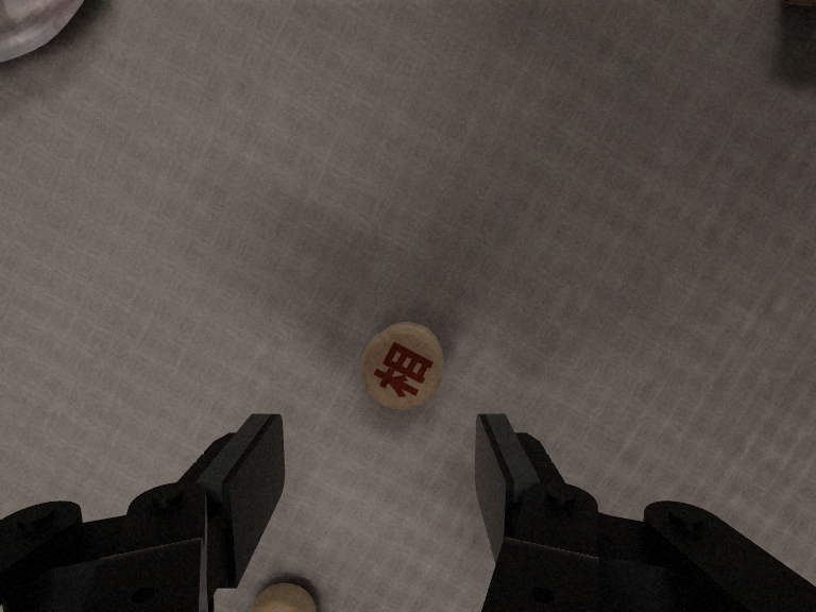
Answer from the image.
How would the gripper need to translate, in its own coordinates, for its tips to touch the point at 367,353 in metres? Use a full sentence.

The end effector reaches the point at 367,353 with its fingertips after moving 0.004 m left, 0.021 m up and 0.021 m forward.

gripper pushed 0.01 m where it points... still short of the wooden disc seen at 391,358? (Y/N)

Y

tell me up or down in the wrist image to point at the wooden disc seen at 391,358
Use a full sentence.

To point right at the wooden disc seen at 391,358, the image-frame shift for the gripper is up.

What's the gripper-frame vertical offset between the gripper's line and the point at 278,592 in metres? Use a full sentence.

The up/down offset of the point at 278,592 from the tool axis, in the tool frame, is 0.076 m down.

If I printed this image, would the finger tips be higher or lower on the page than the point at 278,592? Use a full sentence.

The finger tips are higher in the image.

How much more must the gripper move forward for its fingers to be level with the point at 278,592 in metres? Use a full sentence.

The gripper's remaining advance to be level with the point at 278,592 is 0.044 m.

